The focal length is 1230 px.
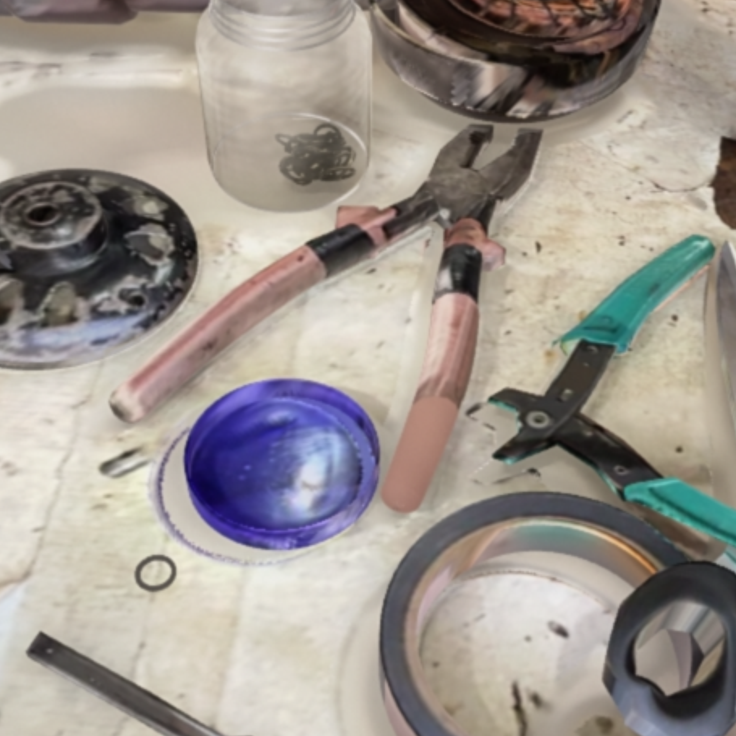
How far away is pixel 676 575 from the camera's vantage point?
402 mm

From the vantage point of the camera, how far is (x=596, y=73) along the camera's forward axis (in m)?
0.58

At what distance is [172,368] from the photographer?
49.6 cm

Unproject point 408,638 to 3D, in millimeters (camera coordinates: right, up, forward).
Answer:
(14, -89, 410)

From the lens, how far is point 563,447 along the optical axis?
1.555ft

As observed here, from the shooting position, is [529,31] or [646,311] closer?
[646,311]

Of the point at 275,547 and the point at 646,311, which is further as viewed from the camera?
the point at 646,311

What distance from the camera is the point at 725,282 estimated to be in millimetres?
542

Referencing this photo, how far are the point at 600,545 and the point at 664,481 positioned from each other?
3.3cm

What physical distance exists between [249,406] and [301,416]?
22 millimetres

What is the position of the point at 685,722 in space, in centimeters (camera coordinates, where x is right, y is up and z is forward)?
(9.6, -10.7, 37.1)

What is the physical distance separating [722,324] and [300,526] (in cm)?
20.3

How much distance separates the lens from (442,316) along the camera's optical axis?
51.2cm

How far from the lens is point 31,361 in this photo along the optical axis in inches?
20.10

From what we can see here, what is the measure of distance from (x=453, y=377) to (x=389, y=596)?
105 mm

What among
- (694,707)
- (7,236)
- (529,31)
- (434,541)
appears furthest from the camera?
(529,31)

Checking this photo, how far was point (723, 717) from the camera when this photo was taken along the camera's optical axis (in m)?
0.37
